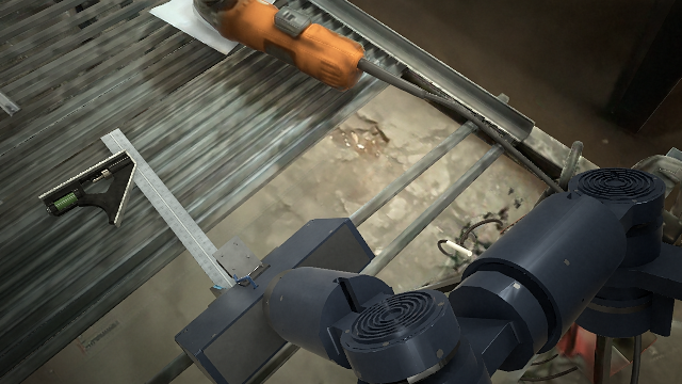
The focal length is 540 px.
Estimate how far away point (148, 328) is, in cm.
144.9
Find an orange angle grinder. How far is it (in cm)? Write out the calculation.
Position in the image: (240, 22)
Edges: (299, 70), (320, 24)
Span in pixels = √((320 - 299)² + (70 - 24)²) = 51 px
Real span ≈ 6.6 cm
Distance = focal length · real span / span in pixels = 540 · 6.6 / 51 = 69.9 cm
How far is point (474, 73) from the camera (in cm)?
201.6
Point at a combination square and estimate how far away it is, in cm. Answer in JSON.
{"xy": [129, 165], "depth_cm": 65.3}
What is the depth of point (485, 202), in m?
1.695
